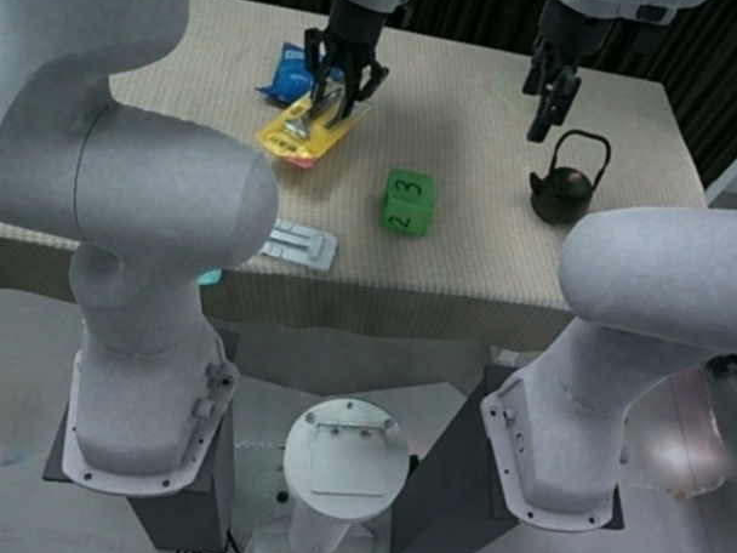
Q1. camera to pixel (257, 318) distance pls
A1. 0.996 m

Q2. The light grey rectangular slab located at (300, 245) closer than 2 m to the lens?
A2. Yes

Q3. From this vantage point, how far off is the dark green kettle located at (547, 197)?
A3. 0.991 m

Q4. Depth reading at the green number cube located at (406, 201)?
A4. 0.902 m

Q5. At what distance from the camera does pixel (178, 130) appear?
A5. 0.458 m

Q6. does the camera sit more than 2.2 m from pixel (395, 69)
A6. No

